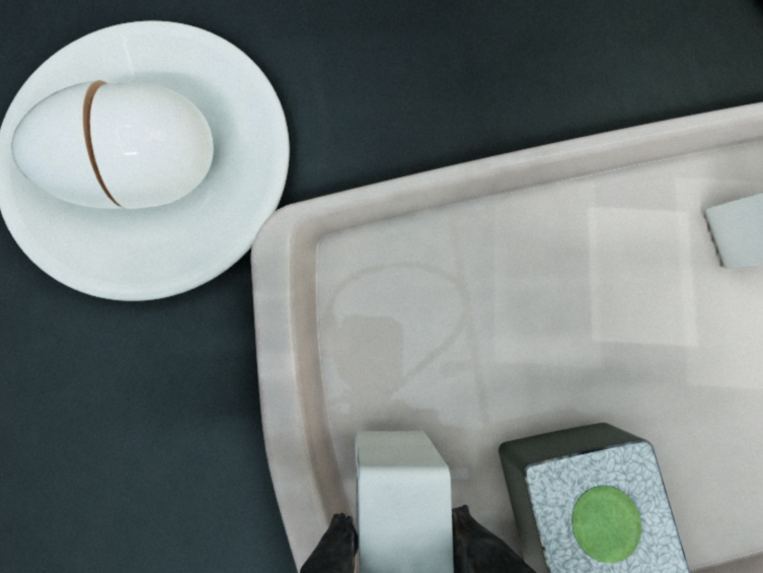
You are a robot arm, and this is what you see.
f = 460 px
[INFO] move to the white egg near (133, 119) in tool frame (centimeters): 7.2 left / 9.1 up / 4.5 forward
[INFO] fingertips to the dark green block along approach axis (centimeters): 1.4
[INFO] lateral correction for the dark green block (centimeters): 5.9 right
